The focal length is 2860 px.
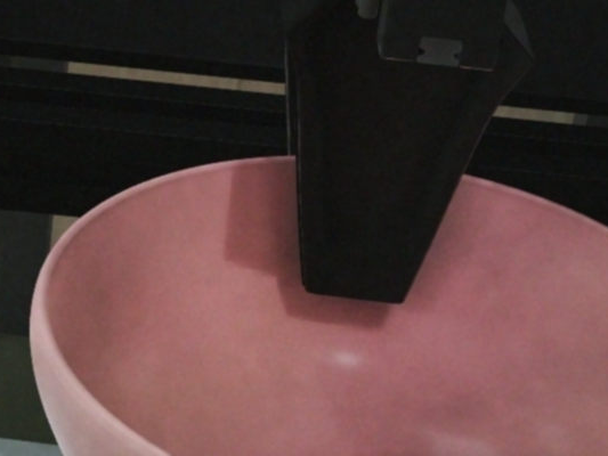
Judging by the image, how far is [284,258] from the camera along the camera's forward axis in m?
0.580

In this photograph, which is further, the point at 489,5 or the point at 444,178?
the point at 444,178

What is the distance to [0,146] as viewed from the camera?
79.3cm

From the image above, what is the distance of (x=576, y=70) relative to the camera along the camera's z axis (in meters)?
0.844

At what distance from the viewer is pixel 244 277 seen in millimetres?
577

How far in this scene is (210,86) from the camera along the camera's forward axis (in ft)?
7.469

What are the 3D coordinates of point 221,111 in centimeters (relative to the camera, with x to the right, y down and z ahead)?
(-2.3, -3.3, 81.1)

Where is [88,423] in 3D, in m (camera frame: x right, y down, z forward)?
(-0.037, 0.033, 0.487)

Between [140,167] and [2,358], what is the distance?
1.880 feet

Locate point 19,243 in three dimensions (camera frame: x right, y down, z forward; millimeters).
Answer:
(-134, 7, 1351)

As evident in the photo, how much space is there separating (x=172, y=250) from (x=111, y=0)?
0.942 feet

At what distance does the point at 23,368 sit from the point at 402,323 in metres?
0.790

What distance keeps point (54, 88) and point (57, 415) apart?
0.319 m

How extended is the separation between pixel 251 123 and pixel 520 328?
24.8 cm

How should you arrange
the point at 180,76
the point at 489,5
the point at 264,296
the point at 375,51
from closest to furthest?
the point at 489,5, the point at 375,51, the point at 264,296, the point at 180,76

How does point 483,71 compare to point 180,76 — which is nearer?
point 483,71

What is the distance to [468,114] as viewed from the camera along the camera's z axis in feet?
1.789

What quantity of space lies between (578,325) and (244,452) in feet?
0.234

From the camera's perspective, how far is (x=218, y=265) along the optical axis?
574 mm

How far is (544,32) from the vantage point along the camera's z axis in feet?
2.827

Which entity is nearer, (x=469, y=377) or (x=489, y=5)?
(x=489, y=5)

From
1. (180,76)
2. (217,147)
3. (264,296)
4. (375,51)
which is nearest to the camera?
(375,51)

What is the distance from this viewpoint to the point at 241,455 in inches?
22.27
